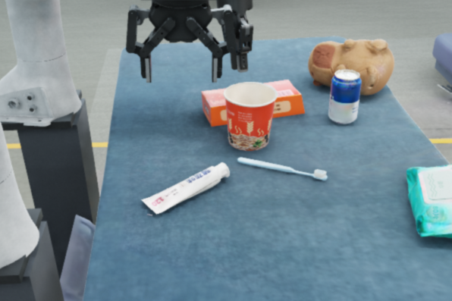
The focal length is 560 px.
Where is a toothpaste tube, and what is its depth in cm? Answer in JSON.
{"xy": [171, 193], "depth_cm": 103.5}
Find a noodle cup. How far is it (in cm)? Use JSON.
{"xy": [252, 113], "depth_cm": 113.5}
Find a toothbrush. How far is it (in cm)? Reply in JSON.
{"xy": [321, 173], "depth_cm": 108.7}
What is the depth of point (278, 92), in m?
1.310
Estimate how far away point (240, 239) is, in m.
0.952
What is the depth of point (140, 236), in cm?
96.3
